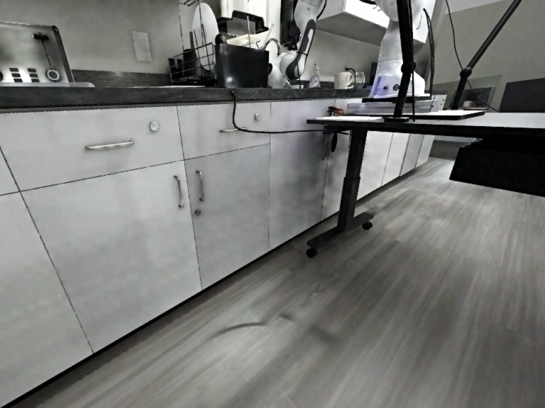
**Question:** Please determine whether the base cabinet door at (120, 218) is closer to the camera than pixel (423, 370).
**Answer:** yes

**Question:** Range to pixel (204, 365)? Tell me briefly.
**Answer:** Around 0.750 meters.

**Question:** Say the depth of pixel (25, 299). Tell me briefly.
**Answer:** Looks like 0.479 meters.

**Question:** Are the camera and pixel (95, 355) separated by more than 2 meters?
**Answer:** no

